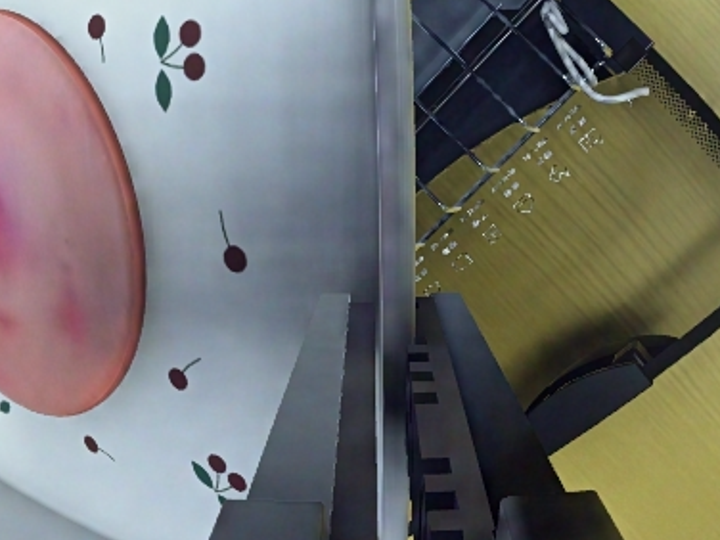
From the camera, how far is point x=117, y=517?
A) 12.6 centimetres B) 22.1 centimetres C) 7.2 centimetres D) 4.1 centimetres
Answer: A
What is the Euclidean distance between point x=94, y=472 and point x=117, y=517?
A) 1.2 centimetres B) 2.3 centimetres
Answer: A
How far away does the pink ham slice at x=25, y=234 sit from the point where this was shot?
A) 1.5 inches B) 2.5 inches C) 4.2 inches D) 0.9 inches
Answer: C
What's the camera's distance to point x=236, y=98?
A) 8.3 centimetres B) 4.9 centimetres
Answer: A
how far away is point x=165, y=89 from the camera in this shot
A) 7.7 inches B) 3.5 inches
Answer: B
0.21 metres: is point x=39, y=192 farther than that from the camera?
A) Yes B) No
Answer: B
